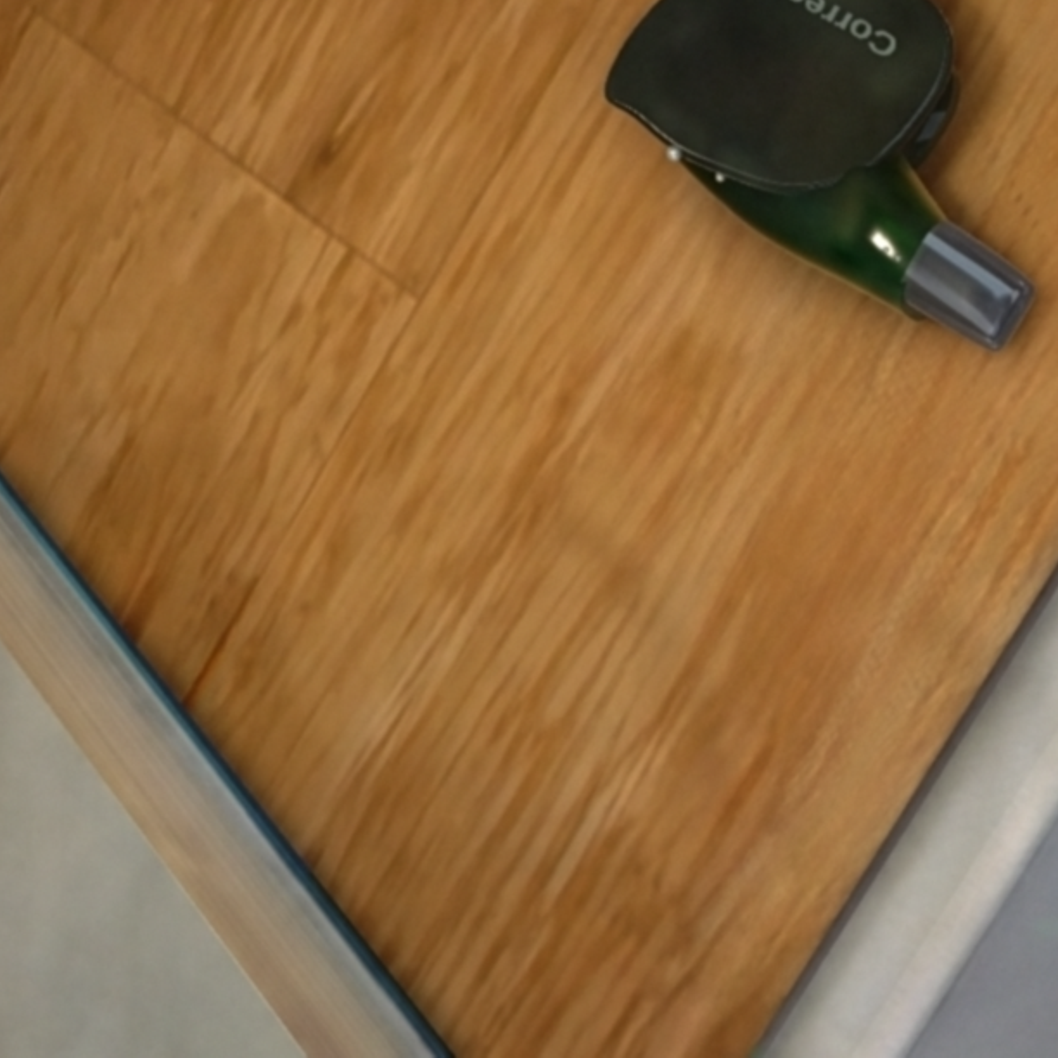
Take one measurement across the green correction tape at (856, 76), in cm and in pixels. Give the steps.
True span ≈ 4.6 cm
Edges: (776, 245), (945, 19)
Apparent span = √((945 − 776)² + (245 − 19)²) = 282 px
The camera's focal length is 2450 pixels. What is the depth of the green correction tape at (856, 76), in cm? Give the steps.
Depth = focal length × true span / apparent span = 2450 × 4.6 / 282 = 40.0 cm
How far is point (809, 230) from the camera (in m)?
0.399
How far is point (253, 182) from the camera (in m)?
0.484
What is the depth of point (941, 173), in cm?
40.7
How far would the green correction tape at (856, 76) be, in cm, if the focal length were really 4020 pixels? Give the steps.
Depth = focal length × true span / apparent span = 4020 × 4.6 / 282 = 65.6 cm
